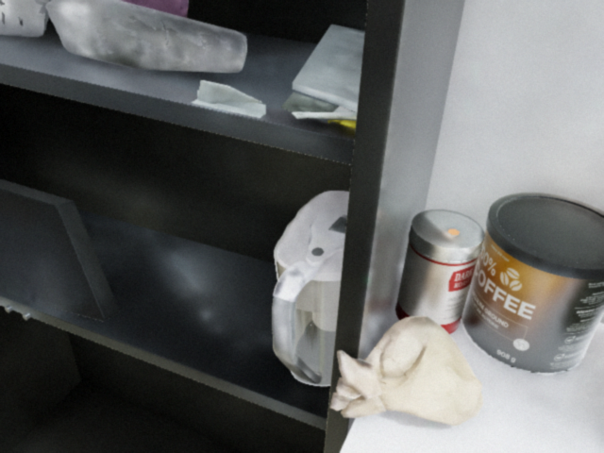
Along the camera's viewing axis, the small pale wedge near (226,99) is 53.0 cm out.
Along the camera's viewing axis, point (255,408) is 127.3 cm out.
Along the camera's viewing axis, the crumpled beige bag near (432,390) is 56.5 cm out.
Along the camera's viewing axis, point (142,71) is 62.2 cm out.
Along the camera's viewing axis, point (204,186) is 98.2 cm out.
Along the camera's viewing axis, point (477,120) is 72.8 cm out.
